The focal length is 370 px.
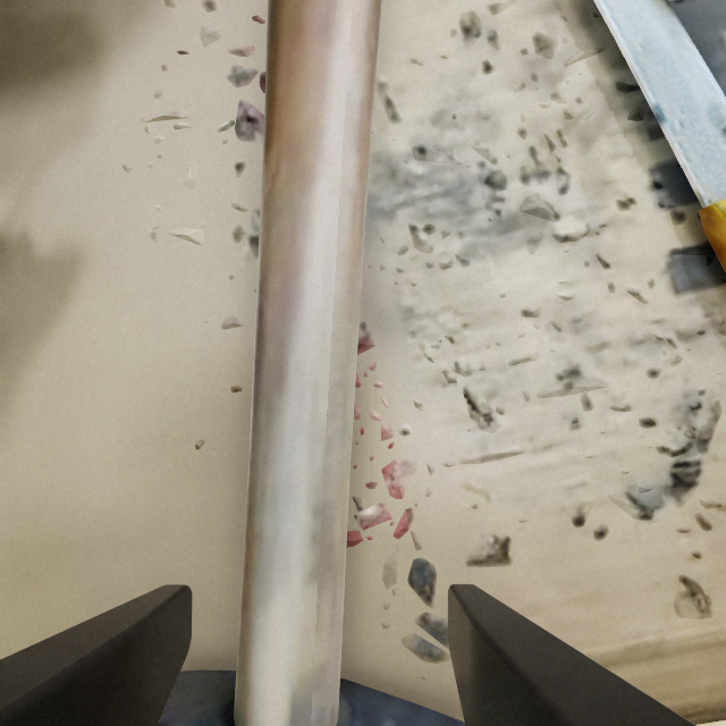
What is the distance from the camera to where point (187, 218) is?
118 mm

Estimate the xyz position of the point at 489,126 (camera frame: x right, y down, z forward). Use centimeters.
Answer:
(4.0, -7.4, 11.7)

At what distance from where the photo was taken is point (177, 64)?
11.9cm

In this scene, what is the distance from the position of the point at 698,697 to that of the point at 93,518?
194mm

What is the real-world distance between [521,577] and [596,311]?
0.09 m

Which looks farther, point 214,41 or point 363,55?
point 214,41

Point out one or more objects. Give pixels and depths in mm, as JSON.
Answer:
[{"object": "large cardboard mat", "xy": [608, 601], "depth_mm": 114}]

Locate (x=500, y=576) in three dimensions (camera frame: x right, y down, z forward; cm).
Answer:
(4.3, 6.6, 11.5)

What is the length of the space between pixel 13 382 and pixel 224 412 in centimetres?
6.8

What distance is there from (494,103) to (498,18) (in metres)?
0.03

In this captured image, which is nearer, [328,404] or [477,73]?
[328,404]

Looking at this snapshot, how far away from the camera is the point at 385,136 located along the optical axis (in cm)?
11.7

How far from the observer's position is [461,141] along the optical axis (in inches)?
4.60

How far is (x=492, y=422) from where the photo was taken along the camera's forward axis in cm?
11.5

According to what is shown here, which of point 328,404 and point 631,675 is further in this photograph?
point 631,675

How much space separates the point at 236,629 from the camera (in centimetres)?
11.6

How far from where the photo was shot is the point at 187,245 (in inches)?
4.65

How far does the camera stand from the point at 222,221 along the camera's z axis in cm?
11.8
